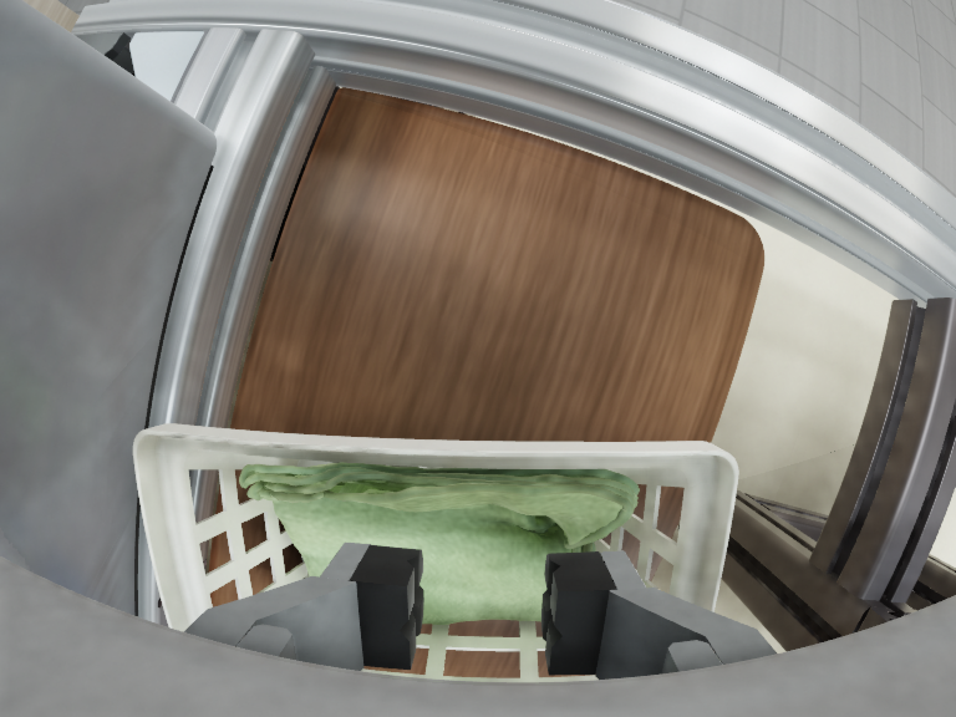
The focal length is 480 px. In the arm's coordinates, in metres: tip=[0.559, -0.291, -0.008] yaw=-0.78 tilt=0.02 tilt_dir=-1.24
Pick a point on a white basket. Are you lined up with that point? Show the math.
White basket: pixel (171, 443)
Going straight down, the gripper lands at: (485, 504)
Gap right in the image ≈ -0.082 m
Gap up in the image ≈ 0.017 m
Image right, in the arm's axes = (cos(yaw), sin(yaw)) = (cos(-0.78), sin(-0.78)) = (0.711, -0.703)
Image up, in the arm's axes = (-sin(yaw), cos(yaw)) = (0.703, 0.711)
Move = gap right · image right + gap up · image up = -0.082 · (0.711, -0.703) + 0.017 · (0.703, 0.711) = (-0.046, 0.070) m
New position = tip + move = (0.559, -0.291) + (-0.046, 0.070) = (0.513, -0.221) m
Length of the move = √((-0.046)² + 0.070²) = 0.084 m
Lined up (within 0.02 m)? 0.084 ≥ 0.02, so no
